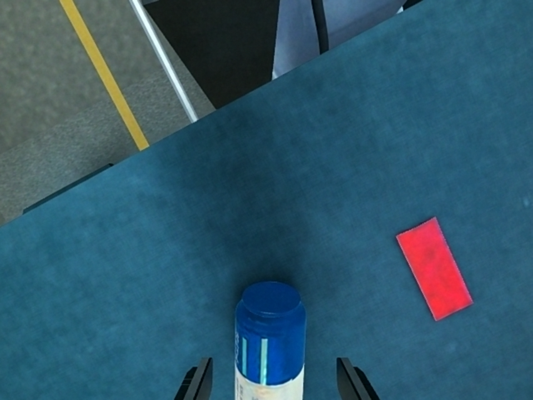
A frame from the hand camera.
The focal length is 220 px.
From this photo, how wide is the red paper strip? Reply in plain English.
The red paper strip is roughly 4.4 cm across.

